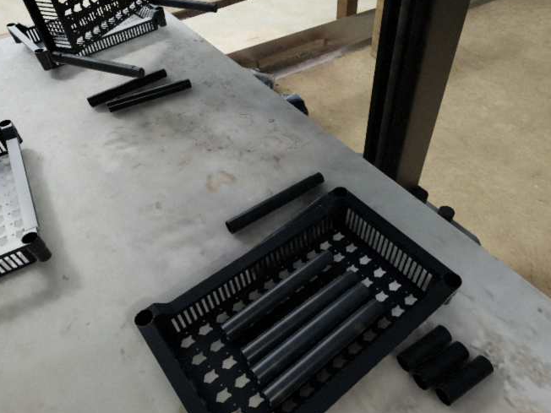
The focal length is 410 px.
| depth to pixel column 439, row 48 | 70.8 centimetres. |
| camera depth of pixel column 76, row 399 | 36.7 centimetres. |
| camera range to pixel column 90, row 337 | 40.6 centimetres. |
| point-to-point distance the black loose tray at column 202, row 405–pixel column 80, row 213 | 31.3 centimetres. |
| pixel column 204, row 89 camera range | 69.9 centimetres. |
